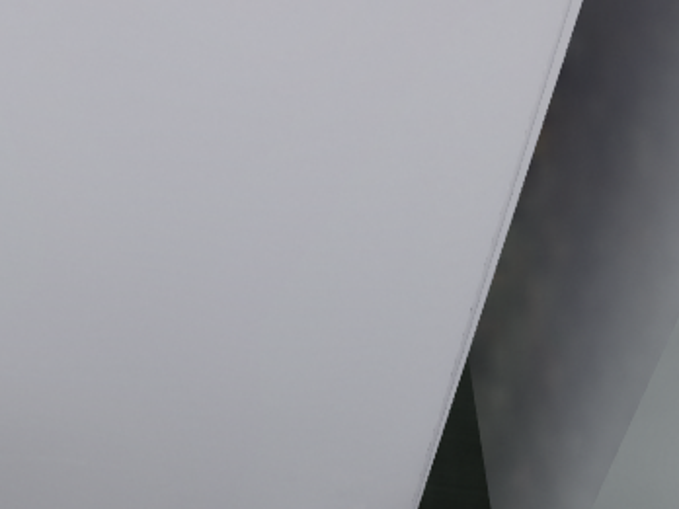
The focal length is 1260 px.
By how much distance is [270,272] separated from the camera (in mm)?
924

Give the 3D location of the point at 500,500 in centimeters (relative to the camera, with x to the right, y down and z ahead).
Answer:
(16.9, 26.3, 137.9)

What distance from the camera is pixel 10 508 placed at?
1.08 meters

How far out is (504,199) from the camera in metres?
0.90

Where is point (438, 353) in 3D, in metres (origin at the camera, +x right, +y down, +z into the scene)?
(0.074, 0.076, 0.984)

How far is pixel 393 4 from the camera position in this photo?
794mm

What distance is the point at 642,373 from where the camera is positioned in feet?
3.35

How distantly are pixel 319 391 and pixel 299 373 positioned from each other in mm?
25

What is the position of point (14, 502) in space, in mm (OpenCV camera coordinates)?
(-284, 217, 1077)

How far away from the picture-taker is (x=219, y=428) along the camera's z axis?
1025 mm

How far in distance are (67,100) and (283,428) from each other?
34.6 cm

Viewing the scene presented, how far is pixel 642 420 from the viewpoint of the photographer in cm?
103.4

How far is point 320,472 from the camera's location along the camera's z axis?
106.4 cm

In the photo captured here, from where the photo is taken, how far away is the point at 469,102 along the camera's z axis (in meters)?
0.84
